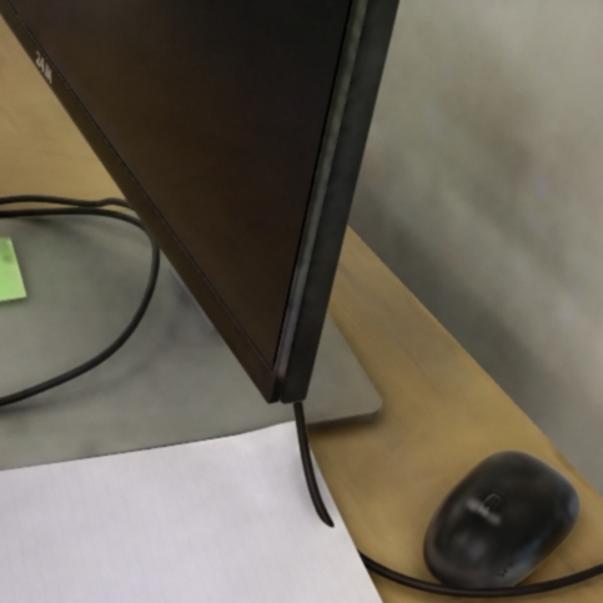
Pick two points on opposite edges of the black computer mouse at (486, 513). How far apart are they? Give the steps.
Actual size ~ 6.2 cm
Edges: (456, 483), (539, 566)
Apparent size = sqrt((539 - 456)**2 + (566 - 483)**2) = 117 px
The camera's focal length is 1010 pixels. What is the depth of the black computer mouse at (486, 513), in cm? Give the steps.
Depth = focal length * actual size / apparent size = 1010 * 6.2 / 117 = 53.5 cm
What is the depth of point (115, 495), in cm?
51.5
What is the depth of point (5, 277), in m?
0.632
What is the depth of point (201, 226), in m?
0.378
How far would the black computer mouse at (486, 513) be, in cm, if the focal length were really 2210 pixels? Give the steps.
Depth = focal length * actual size / apparent size = 2210 * 6.2 / 117 = 117.1 cm
